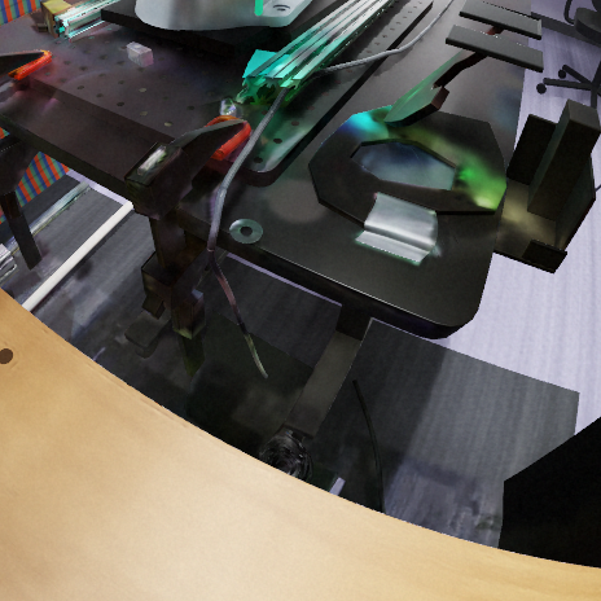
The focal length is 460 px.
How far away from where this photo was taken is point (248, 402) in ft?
3.438

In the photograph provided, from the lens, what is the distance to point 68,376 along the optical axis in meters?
0.188

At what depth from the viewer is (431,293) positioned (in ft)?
0.823

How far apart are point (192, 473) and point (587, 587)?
16.8 cm

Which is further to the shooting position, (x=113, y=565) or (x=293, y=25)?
(x=293, y=25)

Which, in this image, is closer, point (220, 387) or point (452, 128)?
point (452, 128)

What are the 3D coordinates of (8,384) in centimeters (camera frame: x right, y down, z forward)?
(-12.8, 4.6, 18.1)

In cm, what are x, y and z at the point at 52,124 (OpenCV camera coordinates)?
(-19.8, -12.7, 31.0)

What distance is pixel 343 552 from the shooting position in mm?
160

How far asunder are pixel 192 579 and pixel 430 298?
0.180 metres

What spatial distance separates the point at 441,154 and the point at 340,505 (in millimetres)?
251

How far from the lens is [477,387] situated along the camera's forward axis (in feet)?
3.748

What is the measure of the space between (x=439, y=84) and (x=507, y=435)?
1018 millimetres

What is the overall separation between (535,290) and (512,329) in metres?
0.184

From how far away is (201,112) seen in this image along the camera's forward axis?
312 millimetres

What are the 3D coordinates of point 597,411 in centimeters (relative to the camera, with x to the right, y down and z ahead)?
(79.7, 36.3, 109.6)

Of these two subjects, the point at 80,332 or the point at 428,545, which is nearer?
the point at 428,545

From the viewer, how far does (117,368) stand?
3.600 ft

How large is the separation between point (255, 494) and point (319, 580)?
0.042 metres

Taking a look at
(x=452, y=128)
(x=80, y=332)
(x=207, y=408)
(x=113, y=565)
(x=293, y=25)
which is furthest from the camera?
(x=80, y=332)

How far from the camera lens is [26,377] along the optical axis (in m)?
0.184

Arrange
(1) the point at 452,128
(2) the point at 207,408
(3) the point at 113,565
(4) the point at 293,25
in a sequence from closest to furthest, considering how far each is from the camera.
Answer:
(3) the point at 113,565, (1) the point at 452,128, (4) the point at 293,25, (2) the point at 207,408

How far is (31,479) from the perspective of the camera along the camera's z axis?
0.525ft
